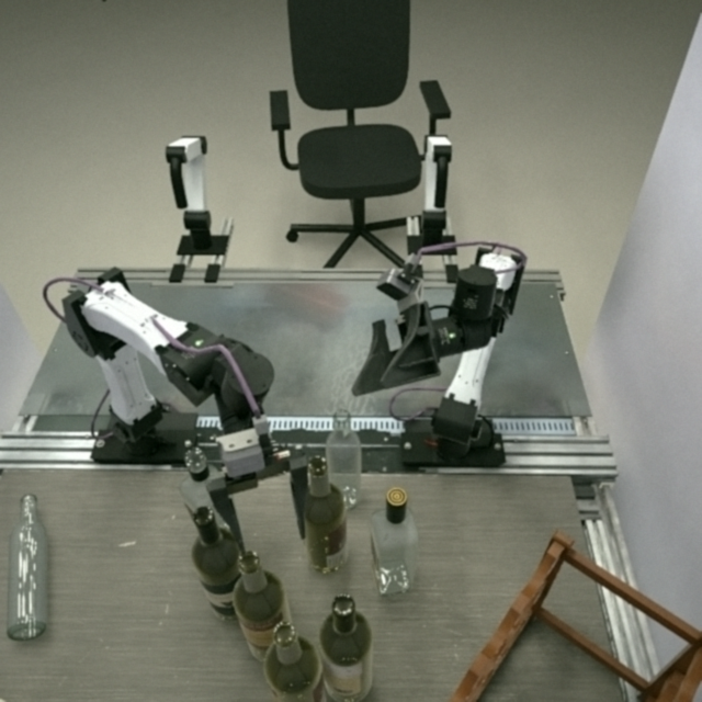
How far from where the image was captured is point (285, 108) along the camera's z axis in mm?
2429

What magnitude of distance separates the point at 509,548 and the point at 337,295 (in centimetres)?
73.6

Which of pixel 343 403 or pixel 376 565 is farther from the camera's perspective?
pixel 343 403

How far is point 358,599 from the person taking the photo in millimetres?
1116

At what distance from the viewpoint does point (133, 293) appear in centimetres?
164.6

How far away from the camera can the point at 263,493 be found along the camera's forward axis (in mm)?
1259

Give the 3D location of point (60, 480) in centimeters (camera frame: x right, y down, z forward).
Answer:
(-56.3, 25.2, 128.5)

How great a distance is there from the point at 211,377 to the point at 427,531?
578mm

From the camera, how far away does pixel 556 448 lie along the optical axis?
1.316 meters

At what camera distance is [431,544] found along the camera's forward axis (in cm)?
118.1

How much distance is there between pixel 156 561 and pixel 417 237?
1044mm

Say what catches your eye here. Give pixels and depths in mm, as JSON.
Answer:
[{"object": "dark wine bottle", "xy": [342, 644], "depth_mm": 862}, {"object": "clear square glass bottle", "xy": [405, 541], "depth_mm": 978}, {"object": "brown wooden wine rack", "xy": [670, 681], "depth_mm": 881}]

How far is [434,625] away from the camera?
3.557ft

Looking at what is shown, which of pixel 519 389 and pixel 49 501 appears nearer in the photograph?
pixel 49 501

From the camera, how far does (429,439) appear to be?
1310mm

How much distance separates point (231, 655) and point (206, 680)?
5.1 cm

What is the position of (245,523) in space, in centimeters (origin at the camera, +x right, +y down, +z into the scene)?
(-19.4, 31.7, 121.6)

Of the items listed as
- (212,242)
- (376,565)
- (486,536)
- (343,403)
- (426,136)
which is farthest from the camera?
(212,242)
